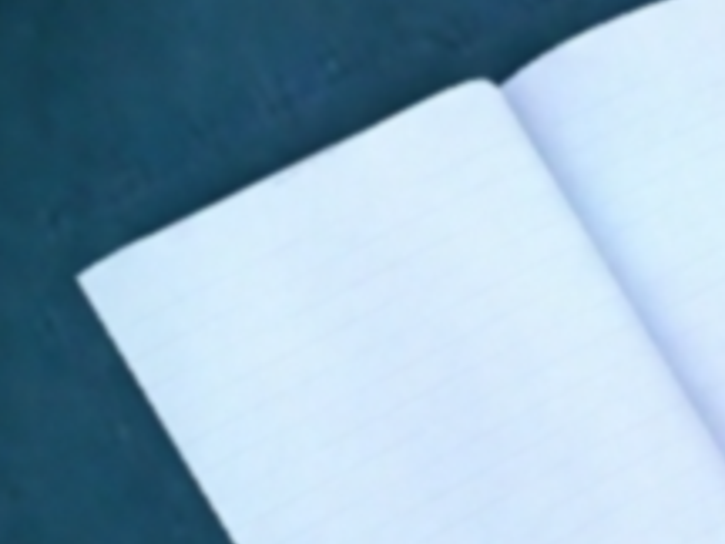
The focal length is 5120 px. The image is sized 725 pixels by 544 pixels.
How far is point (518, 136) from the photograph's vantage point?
131.7cm

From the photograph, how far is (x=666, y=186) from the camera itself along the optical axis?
1.339 m

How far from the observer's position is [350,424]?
4.120ft

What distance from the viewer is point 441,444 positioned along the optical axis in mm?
1264

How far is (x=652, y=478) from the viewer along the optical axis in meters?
1.287

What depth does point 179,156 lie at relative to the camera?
1.275m

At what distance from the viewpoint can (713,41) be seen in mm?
1370

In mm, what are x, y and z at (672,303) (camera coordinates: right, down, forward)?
(80, 8, 1326)

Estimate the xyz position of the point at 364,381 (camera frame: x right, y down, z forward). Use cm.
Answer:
(0.0, 2.7, 126.2)

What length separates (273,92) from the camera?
129.8cm

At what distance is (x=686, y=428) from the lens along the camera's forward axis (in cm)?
130.5

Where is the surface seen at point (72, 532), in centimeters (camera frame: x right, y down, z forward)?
(-6.8, 6.1, 121.2)
